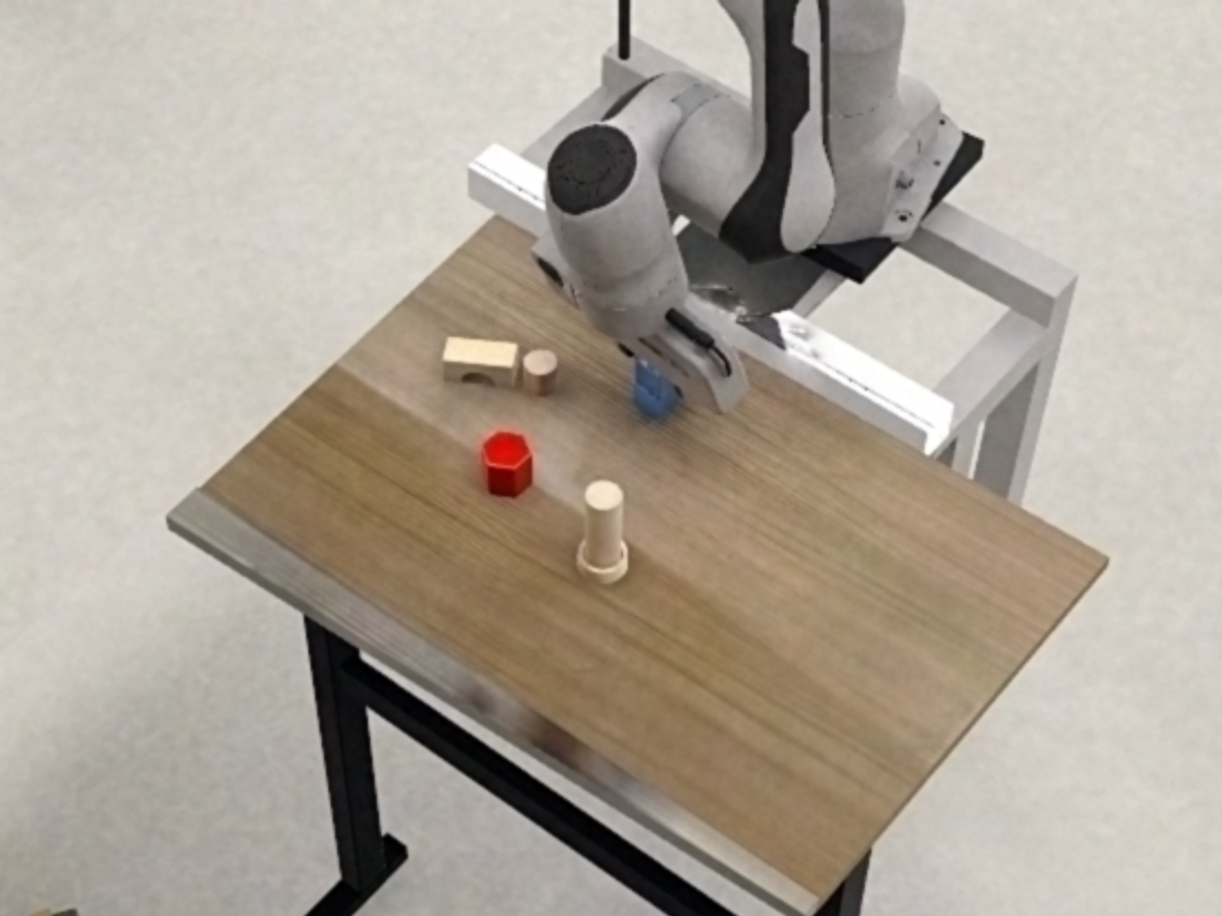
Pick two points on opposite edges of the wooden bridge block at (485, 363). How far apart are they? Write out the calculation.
Real size ≈ 6.4 cm
Edge pixels: (443, 358), (518, 367)
Apparent size = √((518 − 443)² + (367 − 358)²) = 76 px
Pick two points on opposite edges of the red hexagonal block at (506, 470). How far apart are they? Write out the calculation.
Real size ≈ 5.2 cm
Edge pixels: (506, 433), (506, 496)
Apparent size = 496 − 433 = 63 px
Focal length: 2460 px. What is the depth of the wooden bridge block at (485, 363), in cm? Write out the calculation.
Distance from the camera = focal length × real size ÷ apparent size = 2460 × 6.4 ÷ 76 = 207.2 cm
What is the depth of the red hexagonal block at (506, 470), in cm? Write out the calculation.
Distance from the camera = focal length × real size ÷ apparent size = 2460 × 5.2 ÷ 63 = 203.0 cm
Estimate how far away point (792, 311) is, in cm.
215.7
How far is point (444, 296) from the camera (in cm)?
216.4
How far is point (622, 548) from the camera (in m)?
1.969
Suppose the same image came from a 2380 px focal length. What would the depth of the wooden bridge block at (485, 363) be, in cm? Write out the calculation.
Distance from the camera = focal length × real size ÷ apparent size = 2380 × 6.4 ÷ 76 = 200.4 cm
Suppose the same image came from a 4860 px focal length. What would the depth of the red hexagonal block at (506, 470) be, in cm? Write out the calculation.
Distance from the camera = focal length × real size ÷ apparent size = 4860 × 5.2 ÷ 63 = 401.1 cm
